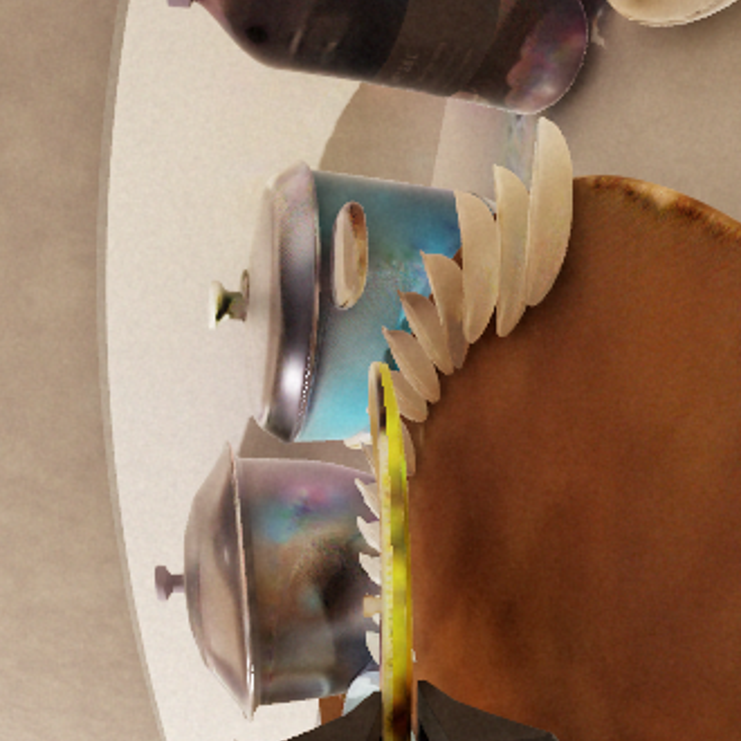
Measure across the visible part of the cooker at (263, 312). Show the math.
Actual span ≈ 20.9 cm
Edge pixels: (263, 186), (263, 431)
Span in the image = 431 - 186 = 245 px
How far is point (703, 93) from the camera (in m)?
0.302
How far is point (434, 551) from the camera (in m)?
0.327
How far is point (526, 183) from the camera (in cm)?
49.9
